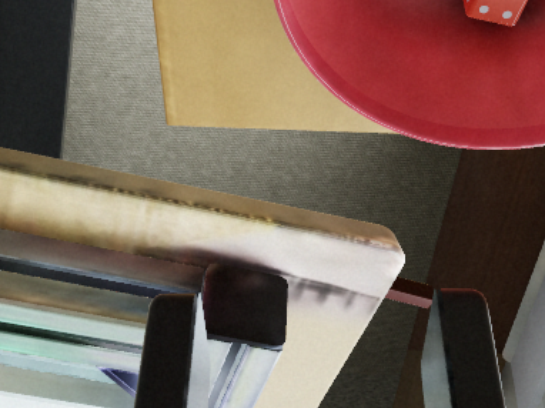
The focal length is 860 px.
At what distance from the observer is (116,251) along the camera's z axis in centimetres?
40.6

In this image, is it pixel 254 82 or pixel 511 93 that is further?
pixel 254 82

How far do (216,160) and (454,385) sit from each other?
1.256 m

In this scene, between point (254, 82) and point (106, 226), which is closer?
point (254, 82)

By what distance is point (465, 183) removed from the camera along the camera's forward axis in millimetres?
1386

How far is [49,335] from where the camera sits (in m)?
0.395

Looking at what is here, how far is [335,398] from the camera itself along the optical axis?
1.882 metres

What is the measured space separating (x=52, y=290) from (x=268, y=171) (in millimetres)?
995

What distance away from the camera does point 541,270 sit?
1.518 meters

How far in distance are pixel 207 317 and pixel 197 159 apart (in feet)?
3.201

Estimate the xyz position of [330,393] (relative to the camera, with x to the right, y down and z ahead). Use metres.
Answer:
(0.125, 0.408, 1.865)

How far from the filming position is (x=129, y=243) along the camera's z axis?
0.406 meters

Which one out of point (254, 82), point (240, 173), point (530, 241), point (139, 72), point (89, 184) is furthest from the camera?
point (530, 241)

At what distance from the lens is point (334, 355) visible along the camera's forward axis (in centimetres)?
46.9

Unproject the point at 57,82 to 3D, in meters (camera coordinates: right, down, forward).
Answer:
(-0.284, -0.162, 1.141)

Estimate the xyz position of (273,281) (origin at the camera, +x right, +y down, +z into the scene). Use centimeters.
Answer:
(0.0, 3.7, 41.4)

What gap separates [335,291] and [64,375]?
0.145 metres

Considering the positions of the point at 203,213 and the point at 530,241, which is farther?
the point at 530,241

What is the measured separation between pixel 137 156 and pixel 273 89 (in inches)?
42.76

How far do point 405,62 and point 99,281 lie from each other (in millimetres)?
211

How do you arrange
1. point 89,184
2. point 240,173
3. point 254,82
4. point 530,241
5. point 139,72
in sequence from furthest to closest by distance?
point 530,241, point 240,173, point 139,72, point 89,184, point 254,82

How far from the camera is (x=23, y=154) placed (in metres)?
0.394

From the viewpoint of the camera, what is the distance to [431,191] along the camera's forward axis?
139.2 centimetres
